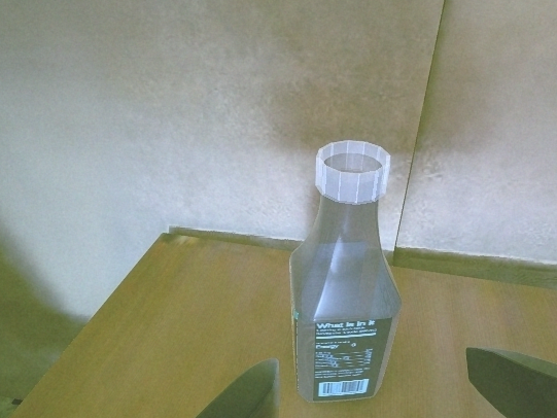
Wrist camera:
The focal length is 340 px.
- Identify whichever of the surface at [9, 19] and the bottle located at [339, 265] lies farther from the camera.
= surface at [9, 19]
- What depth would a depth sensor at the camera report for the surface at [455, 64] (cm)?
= 27.4
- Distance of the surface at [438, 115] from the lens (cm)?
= 30.1
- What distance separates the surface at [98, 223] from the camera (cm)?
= 46.8
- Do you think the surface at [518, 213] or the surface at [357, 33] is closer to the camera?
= surface at [357, 33]
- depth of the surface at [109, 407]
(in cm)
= 26.1
